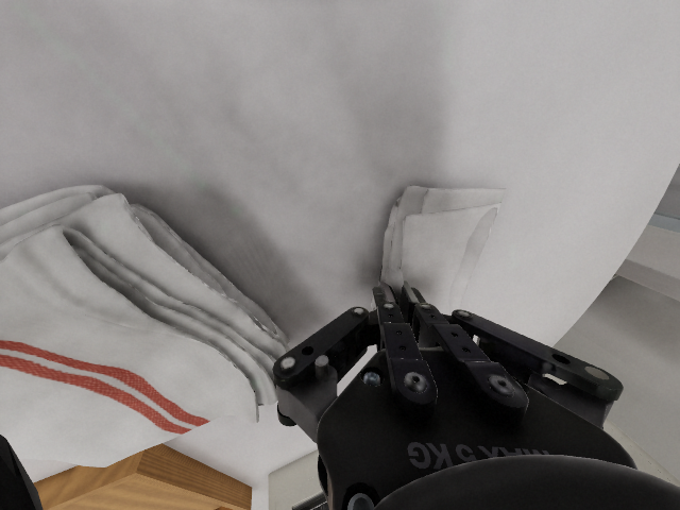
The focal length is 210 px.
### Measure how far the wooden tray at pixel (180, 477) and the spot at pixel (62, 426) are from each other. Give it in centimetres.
It comes to 15.9 centimetres.

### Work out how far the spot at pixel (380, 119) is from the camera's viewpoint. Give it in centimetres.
11.7 centimetres or so.

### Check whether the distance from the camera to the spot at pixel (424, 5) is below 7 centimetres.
No.

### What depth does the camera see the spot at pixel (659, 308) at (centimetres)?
About 58.6 centimetres.

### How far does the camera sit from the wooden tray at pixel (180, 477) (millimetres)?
The wooden tray at pixel (180, 477) sits about 217 millimetres away.

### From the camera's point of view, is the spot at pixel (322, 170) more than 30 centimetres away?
No.

